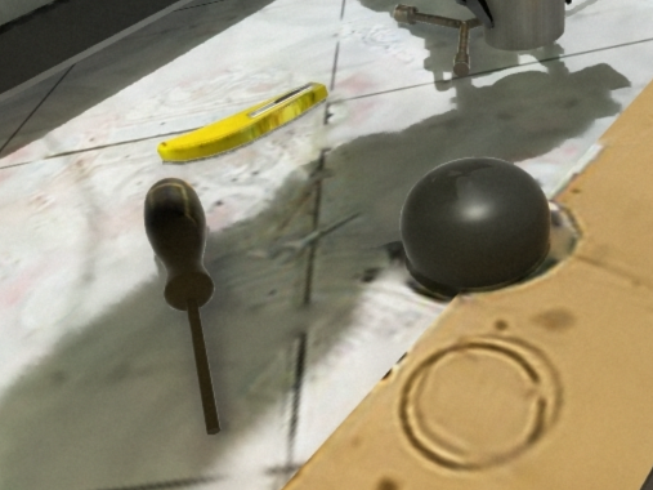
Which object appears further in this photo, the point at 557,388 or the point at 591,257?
the point at 591,257

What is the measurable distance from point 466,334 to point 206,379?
0.12m

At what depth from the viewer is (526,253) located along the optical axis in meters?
0.28

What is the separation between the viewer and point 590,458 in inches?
8.48

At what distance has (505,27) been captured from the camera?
0.38 metres

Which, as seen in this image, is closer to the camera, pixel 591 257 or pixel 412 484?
pixel 412 484

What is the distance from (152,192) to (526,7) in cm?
25.8

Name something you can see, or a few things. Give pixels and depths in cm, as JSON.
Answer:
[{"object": "yellow utility knife", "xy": [276, 112], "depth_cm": 46.3}, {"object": "grey piston", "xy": [517, 7], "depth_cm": 36.5}, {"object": "dark grey dome", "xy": [482, 234], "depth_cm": 27.8}]

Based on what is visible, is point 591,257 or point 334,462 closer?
point 334,462

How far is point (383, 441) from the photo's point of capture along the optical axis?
0.802ft

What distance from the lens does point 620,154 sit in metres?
0.34

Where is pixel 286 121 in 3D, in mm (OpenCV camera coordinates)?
(-30, -95, 472)

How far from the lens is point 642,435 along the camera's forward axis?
0.709ft

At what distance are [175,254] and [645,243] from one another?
9.74 inches

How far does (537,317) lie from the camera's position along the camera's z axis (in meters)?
0.27

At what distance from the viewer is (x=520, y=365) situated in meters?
0.25

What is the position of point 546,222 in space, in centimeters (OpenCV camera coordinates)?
(11.0, -1.1, 28.9)

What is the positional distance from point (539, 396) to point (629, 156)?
0.565ft
